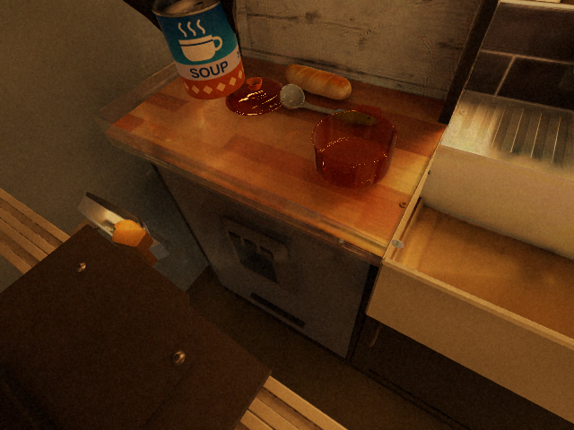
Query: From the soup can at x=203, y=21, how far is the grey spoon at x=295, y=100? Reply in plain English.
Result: Estimated: 0.173 meters.
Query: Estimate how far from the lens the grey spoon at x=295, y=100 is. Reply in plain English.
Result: Close to 0.407 meters.
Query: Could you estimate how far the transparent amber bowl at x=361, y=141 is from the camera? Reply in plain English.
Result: The camera is 0.350 meters from the transparent amber bowl at x=361, y=141.
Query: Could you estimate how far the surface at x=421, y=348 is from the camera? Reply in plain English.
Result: The depth is 0.401 meters.
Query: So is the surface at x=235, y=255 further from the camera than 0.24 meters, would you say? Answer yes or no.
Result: yes
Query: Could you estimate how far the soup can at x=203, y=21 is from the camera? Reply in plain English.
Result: Somewhere near 0.255 meters.
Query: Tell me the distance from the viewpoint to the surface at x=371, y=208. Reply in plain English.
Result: I'd say 0.294 meters.
